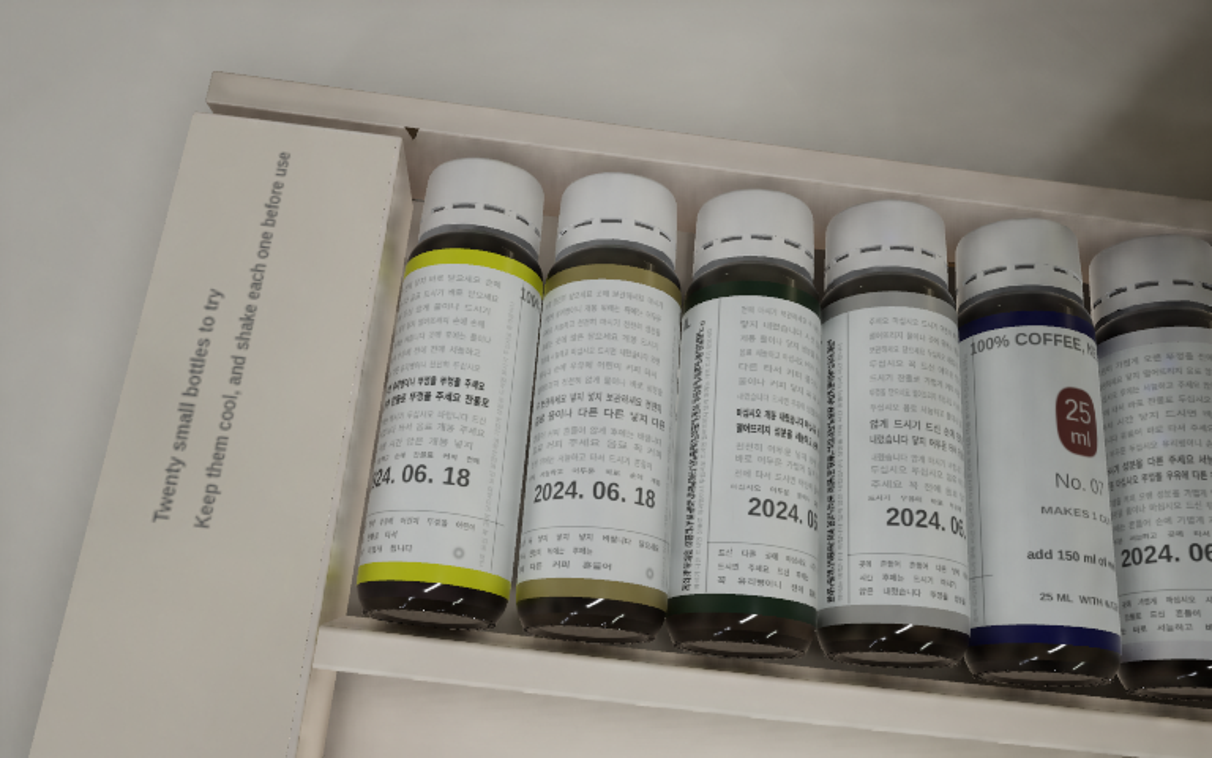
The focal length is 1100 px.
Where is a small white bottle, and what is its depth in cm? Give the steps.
Pixel: (740, 581)
Endpoints: (738, 658), (761, 260)
Apparent size = √((761 - 738)² + (658 - 260)²) = 399 px
True size ≈ 6.5 cm
Depth = focal length · true size / apparent size = 1100 · 6.5 / 399 = 17.9 cm
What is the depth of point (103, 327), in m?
0.20
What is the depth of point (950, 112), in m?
0.23
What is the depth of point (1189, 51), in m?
0.24
